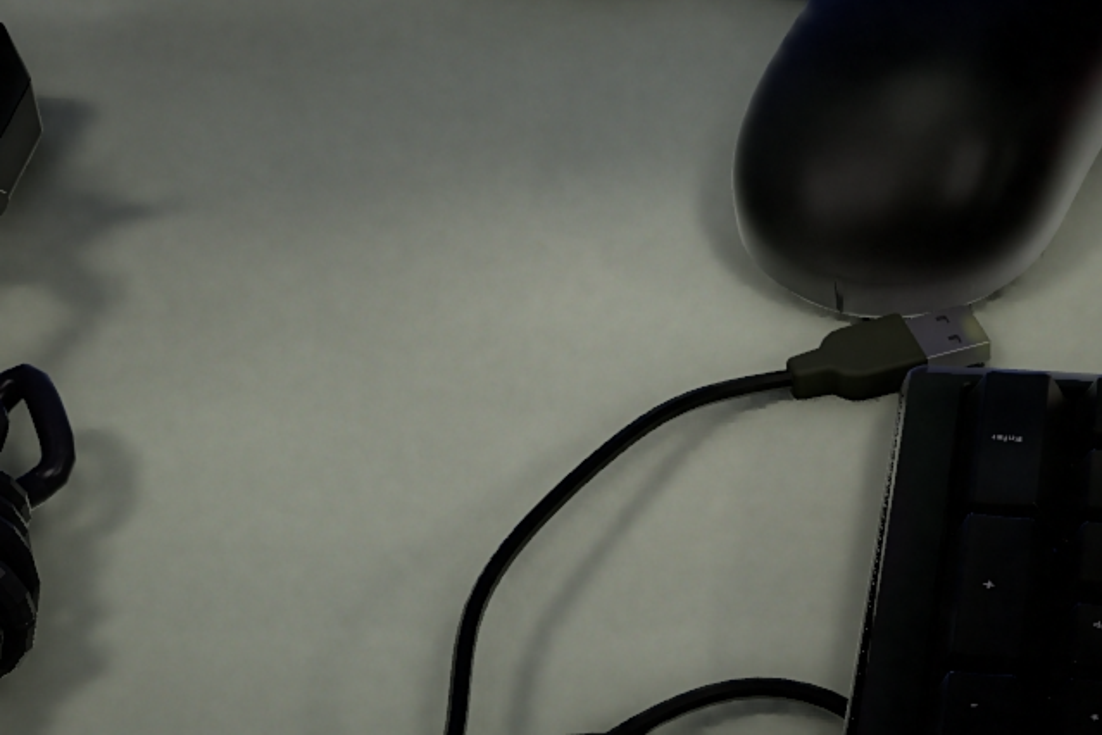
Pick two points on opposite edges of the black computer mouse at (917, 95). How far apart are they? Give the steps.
True span ≈ 6.2 cm
Opposite edges: (790, 27), (1080, 184)
Apparent span = √((1080 − 790)² + (184 − 27)²) = 330 px
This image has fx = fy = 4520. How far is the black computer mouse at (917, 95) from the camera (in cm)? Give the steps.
Distance = focal length × true span ÷ apparent span = 4520 × 6.2 ÷ 330 = 84.9 cm
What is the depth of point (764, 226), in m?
0.828
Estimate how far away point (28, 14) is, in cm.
91.6
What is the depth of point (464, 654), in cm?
74.2
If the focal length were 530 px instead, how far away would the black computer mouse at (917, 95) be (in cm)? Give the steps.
Distance = focal length × true span ÷ apparent span = 530 × 6.2 ÷ 330 = 10.0 cm
